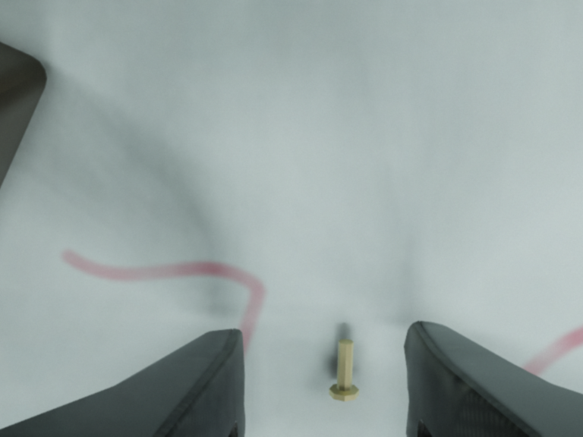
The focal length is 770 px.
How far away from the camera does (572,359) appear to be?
11.8 cm

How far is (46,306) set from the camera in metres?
0.119

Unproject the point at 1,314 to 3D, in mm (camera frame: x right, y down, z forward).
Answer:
(-45, 15, 120)

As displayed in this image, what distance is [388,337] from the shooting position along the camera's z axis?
0.118 meters

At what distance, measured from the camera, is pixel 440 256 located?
11.3cm

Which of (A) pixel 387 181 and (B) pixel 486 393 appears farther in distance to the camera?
(A) pixel 387 181

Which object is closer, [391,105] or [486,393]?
[486,393]

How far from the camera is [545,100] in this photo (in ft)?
0.340

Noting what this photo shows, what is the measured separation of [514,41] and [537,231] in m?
0.028

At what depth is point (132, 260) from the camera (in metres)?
0.115

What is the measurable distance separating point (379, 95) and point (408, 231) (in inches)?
0.80

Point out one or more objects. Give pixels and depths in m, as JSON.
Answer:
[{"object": "small metal fastener", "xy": [346, 355], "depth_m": 0.116}]

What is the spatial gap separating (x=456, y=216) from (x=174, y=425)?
0.207 ft

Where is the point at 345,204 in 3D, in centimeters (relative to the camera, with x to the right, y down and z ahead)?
(0.8, -0.2, 11.1)

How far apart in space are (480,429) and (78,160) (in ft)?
0.227

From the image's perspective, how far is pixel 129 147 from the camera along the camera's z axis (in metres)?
0.109

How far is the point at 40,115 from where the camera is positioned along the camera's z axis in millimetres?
108
